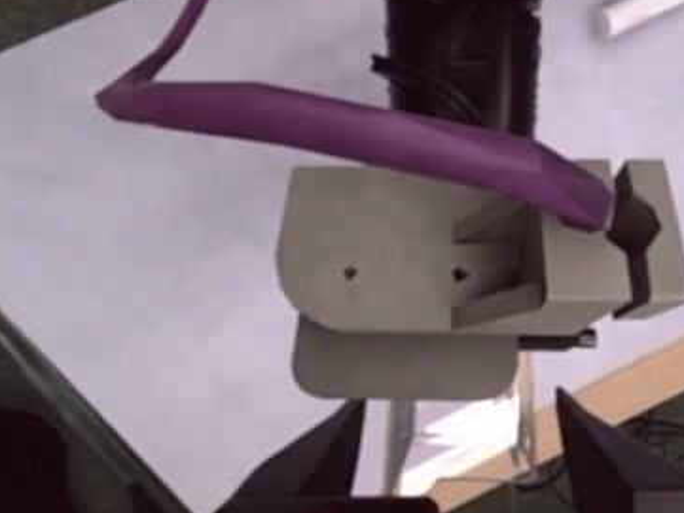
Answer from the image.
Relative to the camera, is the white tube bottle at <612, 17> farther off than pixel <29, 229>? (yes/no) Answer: no
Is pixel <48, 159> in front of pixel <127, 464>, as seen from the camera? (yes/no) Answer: yes
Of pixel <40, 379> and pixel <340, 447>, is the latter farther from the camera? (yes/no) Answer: no
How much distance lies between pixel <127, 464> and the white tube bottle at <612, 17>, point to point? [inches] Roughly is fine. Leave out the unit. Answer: 54
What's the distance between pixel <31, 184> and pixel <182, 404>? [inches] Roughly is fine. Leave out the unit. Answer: 9
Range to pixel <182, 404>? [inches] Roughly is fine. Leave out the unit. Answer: 18
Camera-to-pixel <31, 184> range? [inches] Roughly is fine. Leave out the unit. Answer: 15
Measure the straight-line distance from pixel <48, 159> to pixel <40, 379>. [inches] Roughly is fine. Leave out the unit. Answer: 38
